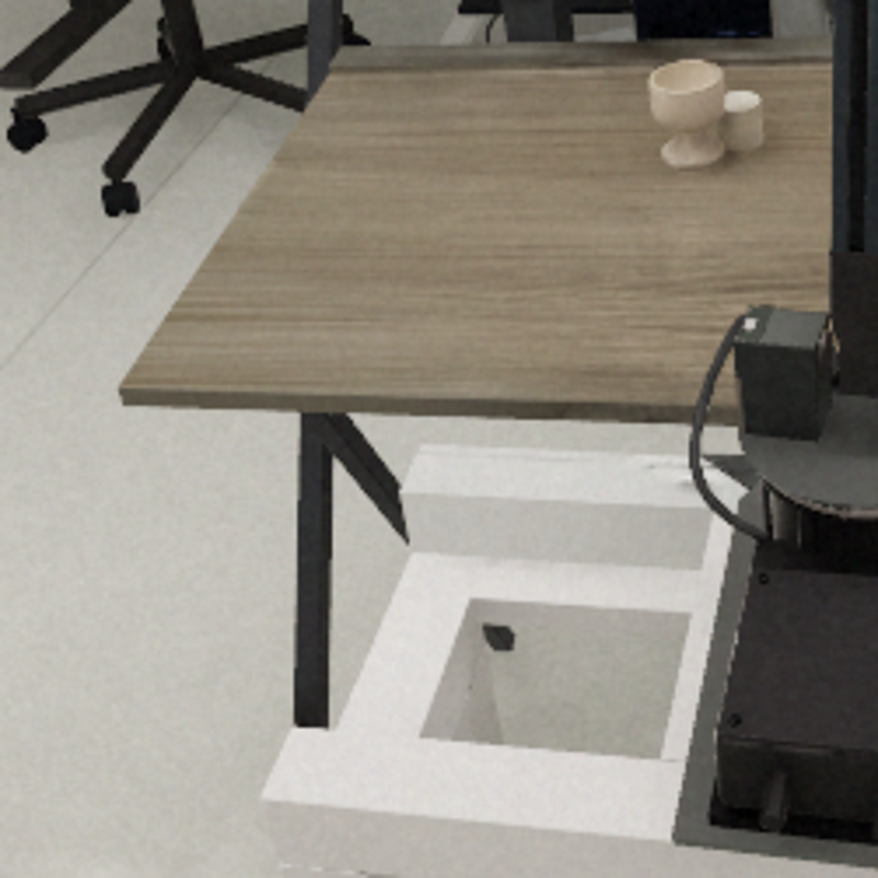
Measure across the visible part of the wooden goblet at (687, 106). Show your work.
Real size ≈ 7.3 cm
Edge pixels: (687, 60), (687, 171)
Size in the image = 171 − 60 = 111 px
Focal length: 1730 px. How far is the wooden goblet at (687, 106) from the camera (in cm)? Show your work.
Depth = focal length × real size / size in the image = 1730 × 7.3 / 111 = 113.8 cm
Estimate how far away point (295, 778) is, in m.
0.71
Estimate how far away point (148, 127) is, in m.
2.77
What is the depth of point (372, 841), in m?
0.70
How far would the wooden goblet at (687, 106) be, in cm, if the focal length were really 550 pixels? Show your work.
Depth = focal length × real size / size in the image = 550 × 7.3 / 111 = 36.2 cm
